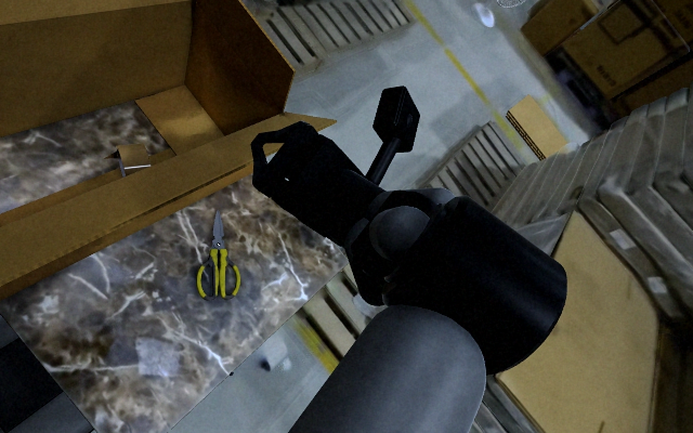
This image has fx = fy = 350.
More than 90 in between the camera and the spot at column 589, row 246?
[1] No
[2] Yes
1
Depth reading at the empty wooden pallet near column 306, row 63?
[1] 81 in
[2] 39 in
1
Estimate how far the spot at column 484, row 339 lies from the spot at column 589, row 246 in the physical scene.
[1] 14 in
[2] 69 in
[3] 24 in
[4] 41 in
2
